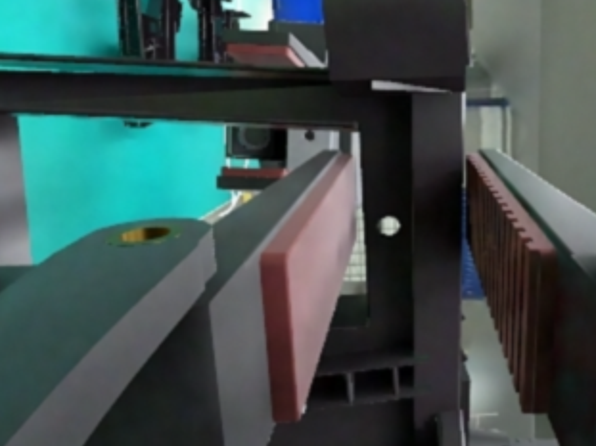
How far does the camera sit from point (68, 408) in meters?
0.03

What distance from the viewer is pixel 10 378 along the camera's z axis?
29 mm

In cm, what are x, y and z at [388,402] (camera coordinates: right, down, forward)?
(2.4, 4.3, 12.6)

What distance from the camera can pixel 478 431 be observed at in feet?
1.84

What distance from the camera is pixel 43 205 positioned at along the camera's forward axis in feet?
1.76

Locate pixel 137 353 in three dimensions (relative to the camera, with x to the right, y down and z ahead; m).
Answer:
(-0.009, 0.008, 0.036)

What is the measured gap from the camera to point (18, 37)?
1.658 feet

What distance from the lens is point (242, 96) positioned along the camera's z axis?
11.7cm

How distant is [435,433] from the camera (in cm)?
12.1

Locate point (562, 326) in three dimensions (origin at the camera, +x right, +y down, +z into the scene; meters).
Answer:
(0.029, 0.011, 0.051)

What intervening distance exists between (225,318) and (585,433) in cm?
3.5

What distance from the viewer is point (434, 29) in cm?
9.3

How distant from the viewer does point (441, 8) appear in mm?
91
